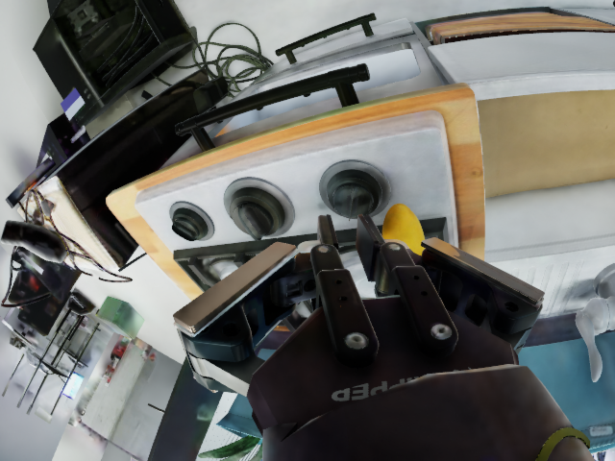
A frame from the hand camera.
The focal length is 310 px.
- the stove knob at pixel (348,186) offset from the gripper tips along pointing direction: 2.6 cm.
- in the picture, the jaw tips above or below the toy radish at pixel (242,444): Above.
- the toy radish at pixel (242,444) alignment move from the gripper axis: 10.0 cm left / 29.4 cm down.
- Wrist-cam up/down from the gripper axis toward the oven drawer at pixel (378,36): Up.
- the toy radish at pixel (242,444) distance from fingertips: 31.0 cm.
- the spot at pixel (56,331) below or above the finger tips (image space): Below.
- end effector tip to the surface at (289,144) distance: 7.5 cm.
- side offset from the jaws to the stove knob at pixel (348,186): 0.7 cm right.
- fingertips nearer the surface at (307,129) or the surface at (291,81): The surface at (307,129).
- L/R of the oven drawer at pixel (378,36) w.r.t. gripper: Right.
